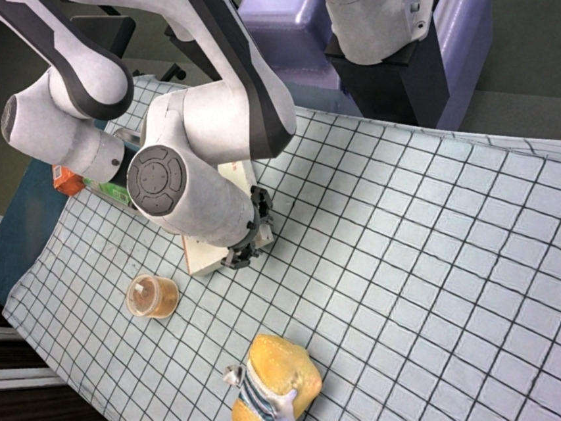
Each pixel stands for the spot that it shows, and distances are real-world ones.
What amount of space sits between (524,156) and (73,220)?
993 millimetres

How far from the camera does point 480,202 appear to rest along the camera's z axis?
1.990 feet

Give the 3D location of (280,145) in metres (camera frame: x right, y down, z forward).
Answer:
(0.000, -0.072, 0.454)

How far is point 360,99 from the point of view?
912 millimetres

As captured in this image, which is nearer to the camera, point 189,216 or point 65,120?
point 189,216

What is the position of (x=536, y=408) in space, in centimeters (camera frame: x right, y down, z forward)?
(31.0, 24.0, 51.0)

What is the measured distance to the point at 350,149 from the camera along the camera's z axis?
0.722 metres

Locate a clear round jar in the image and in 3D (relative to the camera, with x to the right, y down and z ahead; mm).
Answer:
(162,310), at (-228, 192, 771)

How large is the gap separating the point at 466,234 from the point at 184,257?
52.4 centimetres

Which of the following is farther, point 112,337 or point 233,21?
point 112,337

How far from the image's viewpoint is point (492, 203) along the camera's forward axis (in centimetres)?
59.9

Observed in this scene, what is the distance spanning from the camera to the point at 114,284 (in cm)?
90.1

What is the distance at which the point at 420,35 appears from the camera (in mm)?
712

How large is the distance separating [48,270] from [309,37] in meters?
0.855

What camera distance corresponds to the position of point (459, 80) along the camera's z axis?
1097mm

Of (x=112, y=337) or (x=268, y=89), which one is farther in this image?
(x=112, y=337)

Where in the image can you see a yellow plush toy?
(286, 389)

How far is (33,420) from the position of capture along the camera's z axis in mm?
815

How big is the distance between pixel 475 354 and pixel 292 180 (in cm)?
40.0
